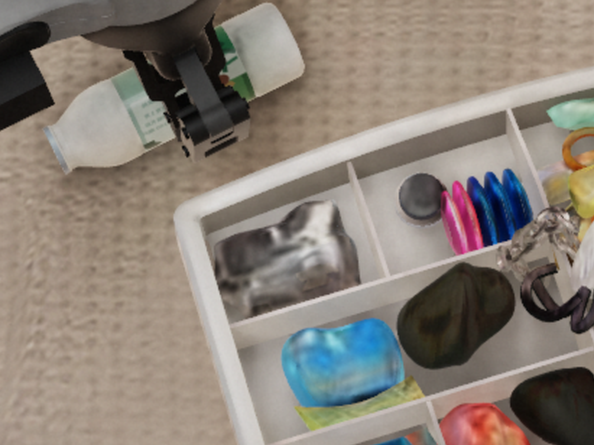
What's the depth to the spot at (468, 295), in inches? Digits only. 33.6
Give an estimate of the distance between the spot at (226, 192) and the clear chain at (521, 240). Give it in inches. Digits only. 4.2
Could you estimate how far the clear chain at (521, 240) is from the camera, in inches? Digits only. 34.1
